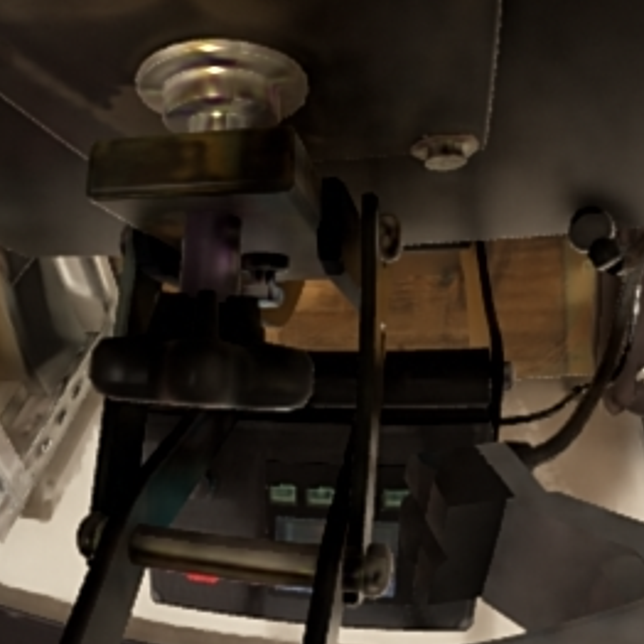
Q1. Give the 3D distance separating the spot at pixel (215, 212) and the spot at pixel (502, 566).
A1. 3.9 in.

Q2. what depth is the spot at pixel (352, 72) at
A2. 5.8 in.

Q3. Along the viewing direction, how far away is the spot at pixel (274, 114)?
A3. 5.7 in.

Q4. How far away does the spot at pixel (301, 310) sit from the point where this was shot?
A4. 22.5 in.

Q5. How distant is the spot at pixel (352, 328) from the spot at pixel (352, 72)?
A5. 17.2 in.

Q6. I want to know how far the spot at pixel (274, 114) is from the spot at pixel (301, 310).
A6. 16.9 in.

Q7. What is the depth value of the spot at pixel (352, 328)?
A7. 22.8 in.

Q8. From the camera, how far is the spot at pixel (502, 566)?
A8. 3.4 in.

